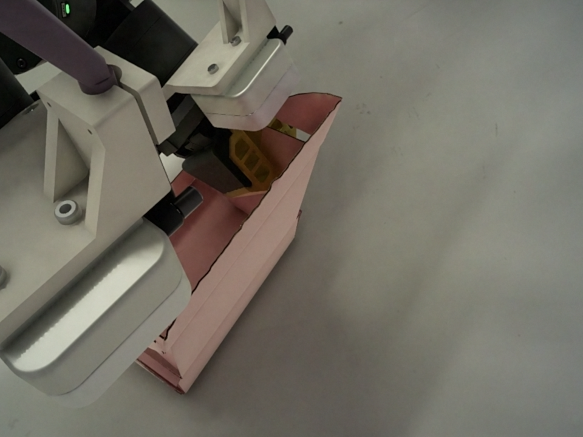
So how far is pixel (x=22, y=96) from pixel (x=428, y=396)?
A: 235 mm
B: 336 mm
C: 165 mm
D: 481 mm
B

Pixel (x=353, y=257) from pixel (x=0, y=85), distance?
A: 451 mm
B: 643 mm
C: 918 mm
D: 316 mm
D

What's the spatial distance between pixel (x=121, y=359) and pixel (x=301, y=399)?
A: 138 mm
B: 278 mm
B

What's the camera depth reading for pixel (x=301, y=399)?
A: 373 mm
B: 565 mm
A

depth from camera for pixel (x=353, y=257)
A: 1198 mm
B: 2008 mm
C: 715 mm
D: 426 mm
D

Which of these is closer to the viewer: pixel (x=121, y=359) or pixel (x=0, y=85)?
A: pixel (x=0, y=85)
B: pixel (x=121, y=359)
B

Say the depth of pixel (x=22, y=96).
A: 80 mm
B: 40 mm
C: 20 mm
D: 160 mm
D

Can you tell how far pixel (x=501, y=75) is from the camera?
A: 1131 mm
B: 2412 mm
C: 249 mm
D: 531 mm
D

